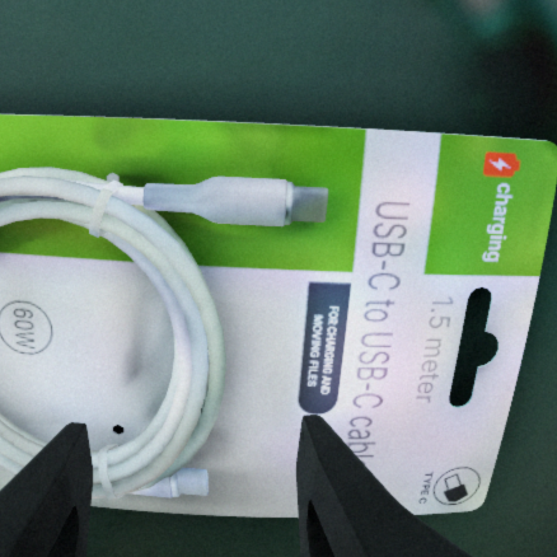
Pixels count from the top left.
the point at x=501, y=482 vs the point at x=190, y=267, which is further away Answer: The point at x=501, y=482.
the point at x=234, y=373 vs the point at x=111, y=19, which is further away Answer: The point at x=234, y=373.
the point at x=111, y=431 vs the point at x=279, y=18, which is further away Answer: The point at x=111, y=431.
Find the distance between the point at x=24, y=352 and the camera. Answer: 0.148 meters.
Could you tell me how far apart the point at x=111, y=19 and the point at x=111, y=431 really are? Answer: 0.096 meters.
